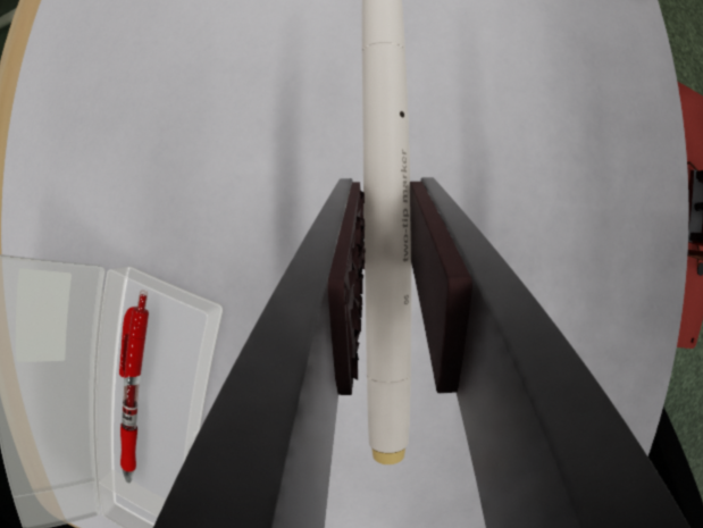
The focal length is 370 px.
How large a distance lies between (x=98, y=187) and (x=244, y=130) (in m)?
0.11

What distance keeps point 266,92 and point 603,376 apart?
0.843 feet

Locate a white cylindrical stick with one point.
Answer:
[385,220]

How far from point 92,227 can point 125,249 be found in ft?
0.10

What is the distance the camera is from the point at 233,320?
19.5 centimetres

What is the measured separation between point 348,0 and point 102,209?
193mm

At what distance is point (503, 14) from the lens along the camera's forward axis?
16.7cm

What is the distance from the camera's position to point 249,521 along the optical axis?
17 mm

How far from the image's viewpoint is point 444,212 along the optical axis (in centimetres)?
6.5

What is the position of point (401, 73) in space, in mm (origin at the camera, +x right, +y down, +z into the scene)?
(13, -49, 87)

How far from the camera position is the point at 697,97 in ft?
1.64

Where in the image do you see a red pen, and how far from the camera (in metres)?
(131,328), 0.187 metres

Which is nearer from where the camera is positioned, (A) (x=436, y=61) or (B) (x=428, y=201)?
(B) (x=428, y=201)

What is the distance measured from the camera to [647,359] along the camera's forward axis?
181 millimetres

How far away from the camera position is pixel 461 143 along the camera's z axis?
17.8 cm

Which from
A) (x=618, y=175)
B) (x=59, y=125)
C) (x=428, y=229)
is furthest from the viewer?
(x=59, y=125)

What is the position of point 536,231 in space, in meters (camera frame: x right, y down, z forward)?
(0.097, -0.016, 0.179)

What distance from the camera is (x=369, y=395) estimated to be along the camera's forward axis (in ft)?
0.32

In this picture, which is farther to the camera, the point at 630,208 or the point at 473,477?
the point at 473,477
